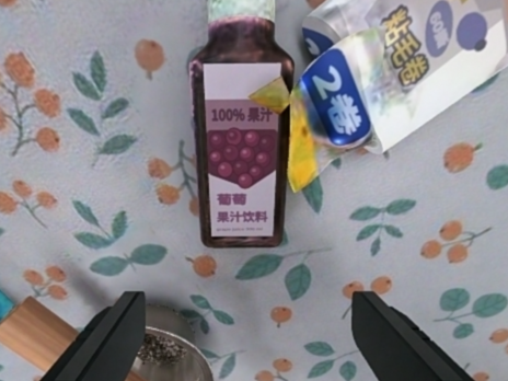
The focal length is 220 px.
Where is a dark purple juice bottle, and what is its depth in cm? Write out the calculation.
Location: (238, 214)
Opposite edges: (241, 16), (241, 248)
Size in the image = 248 - 16 = 232 px
True size ≈ 14.5 cm
Distance = focal length * true size / size in the image = 220 * 14.5 / 232 = 13.8 cm
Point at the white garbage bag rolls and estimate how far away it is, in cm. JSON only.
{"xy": [379, 56], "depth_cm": 11.2}
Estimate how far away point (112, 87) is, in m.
0.164
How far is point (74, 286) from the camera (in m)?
0.219
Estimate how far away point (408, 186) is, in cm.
18.6
